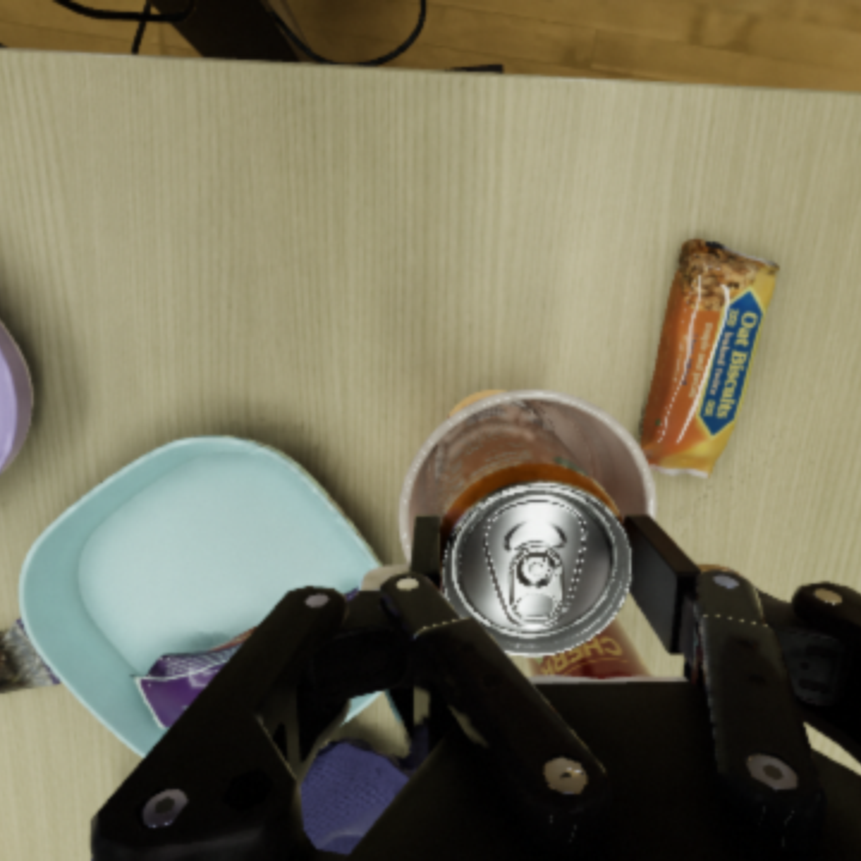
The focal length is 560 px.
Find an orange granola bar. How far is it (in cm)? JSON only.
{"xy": [694, 362], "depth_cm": 28.3}
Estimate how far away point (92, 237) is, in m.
0.286
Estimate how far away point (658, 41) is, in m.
0.908
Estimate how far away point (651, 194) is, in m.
0.287
